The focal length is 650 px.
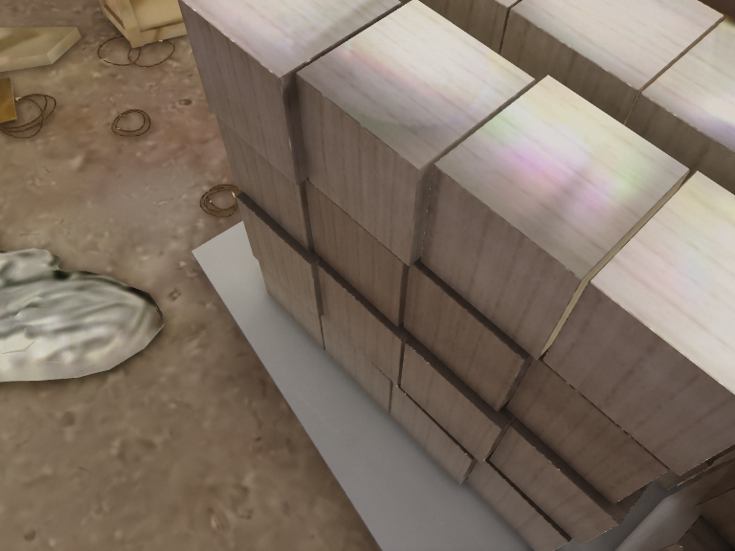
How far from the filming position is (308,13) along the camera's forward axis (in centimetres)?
35.3

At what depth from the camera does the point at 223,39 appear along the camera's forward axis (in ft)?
1.148

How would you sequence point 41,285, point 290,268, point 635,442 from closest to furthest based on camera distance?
1. point 635,442
2. point 290,268
3. point 41,285

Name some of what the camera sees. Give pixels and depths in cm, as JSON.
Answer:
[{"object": "rag", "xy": [63, 319], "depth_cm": 63.6}]

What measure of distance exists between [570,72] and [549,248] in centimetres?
12.9

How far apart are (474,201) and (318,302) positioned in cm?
25.7

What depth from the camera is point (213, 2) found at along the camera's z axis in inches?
14.07

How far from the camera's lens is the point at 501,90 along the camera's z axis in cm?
32.5

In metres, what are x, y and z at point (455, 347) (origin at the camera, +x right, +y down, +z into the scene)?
(0.055, 0.045, 0.405)

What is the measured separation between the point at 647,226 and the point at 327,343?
368 millimetres

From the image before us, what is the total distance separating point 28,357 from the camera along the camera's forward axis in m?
0.619

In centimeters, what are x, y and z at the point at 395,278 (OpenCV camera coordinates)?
(1.8, 0.2, 39.9)

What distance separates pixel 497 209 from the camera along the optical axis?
288 millimetres

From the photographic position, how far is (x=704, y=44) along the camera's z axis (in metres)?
0.344

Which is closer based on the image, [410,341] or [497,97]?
[497,97]

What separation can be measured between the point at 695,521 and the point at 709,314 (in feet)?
0.626

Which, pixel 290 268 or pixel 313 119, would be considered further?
pixel 290 268

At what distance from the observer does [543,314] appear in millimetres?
310
